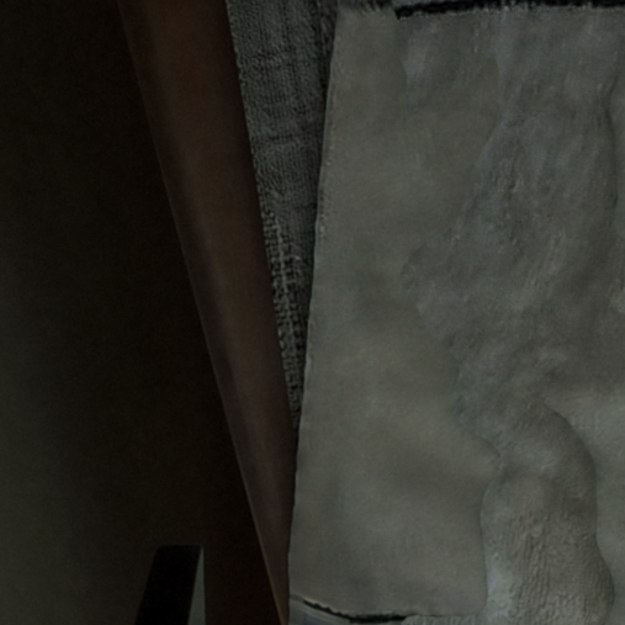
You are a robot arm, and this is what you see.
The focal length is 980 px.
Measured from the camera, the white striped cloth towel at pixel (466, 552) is 0.35 metres away.
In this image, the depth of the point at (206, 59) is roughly 0.33 metres.
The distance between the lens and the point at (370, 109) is 0.32 metres.
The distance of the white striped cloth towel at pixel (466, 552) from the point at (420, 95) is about 0.16 metres.
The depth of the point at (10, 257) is 0.38 metres.
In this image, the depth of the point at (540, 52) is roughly 0.31 metres.
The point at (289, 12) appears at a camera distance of 0.32 metres.
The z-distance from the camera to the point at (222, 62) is 0.33 metres.
